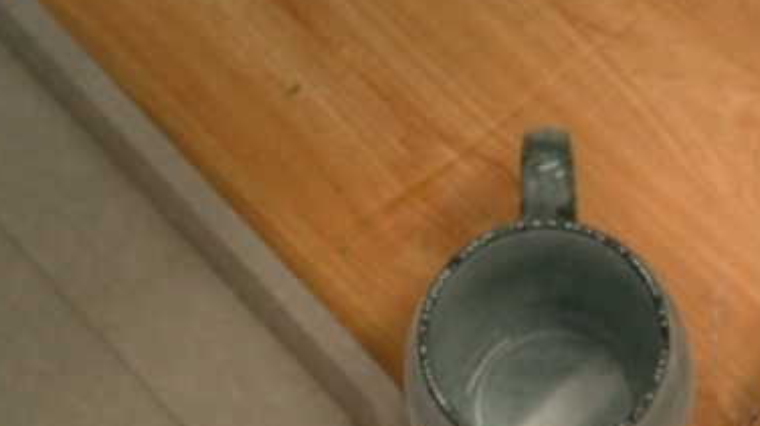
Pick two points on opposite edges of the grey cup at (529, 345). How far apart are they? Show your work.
True size ~ 9.2 cm
Opposite edges: (410, 419), (652, 270)
Size in pixels = sqrt((652 - 410)**2 + (419 - 270)**2) = 284 px
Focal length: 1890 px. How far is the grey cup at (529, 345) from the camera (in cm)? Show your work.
Distance from the camera = focal length * true size / size in pixels = 1890 * 9.2 / 284 = 61.2 cm
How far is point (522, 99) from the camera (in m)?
0.710
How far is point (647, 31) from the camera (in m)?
0.716
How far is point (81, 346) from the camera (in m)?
0.687
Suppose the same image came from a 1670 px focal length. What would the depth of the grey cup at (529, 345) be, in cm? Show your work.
Distance from the camera = focal length * true size / size in pixels = 1670 * 9.2 / 284 = 54.1 cm
